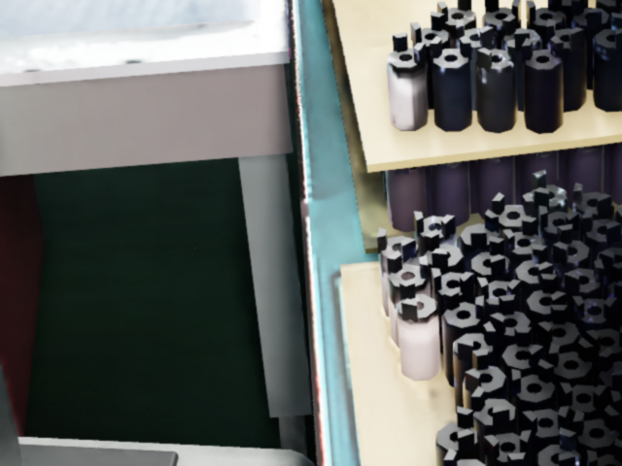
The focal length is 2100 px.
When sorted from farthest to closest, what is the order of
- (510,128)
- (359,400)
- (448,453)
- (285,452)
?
(285,452), (510,128), (359,400), (448,453)

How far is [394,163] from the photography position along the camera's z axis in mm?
1327

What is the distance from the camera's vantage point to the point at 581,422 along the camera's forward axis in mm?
1135

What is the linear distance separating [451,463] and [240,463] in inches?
35.83

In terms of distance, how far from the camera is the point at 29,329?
2452 mm

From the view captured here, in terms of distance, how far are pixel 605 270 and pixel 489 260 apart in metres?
0.071

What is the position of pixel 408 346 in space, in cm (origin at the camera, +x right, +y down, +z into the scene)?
(5.8, 6.7, 124.4)

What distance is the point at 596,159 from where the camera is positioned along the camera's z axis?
1354mm

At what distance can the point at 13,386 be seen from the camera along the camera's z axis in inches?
90.67

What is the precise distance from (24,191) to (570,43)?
127.5cm

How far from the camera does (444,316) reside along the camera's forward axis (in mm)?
1229

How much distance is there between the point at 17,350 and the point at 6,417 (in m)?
0.717

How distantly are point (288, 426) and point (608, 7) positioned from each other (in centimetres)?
97.7

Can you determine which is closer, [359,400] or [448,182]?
[359,400]

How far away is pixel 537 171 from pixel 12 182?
115.2 centimetres

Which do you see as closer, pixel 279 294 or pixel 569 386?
pixel 569 386

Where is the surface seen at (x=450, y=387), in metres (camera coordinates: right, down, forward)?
(0.083, 0.093, 1.253)

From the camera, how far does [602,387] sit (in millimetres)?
1154

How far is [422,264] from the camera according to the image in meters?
1.252

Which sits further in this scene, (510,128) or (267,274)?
(267,274)

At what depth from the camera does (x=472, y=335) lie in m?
1.214

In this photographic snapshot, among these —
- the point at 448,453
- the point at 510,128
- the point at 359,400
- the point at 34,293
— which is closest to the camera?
the point at 448,453

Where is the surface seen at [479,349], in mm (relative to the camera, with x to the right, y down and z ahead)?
(97, 67, 1204)
